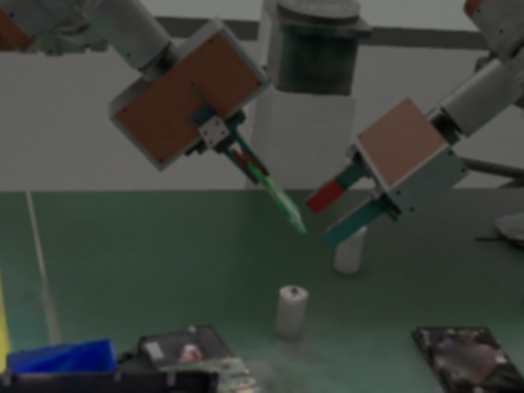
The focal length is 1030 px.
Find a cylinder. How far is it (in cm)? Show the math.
Position in the image: (294, 294)
Opposite edges: (286, 340), (295, 286)
Apparent span = √((295 − 286)² + (340 − 286)²) = 55 px
Physical span ≈ 6.8 cm
Distance = focal length × physical span ÷ apparent span = 1030 × 6.8 ÷ 55 = 127.3 cm
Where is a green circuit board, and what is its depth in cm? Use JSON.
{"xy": [275, 191], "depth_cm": 113.7}
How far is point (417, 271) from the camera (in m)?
1.454
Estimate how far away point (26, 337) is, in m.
1.180
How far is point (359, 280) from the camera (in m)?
1.407
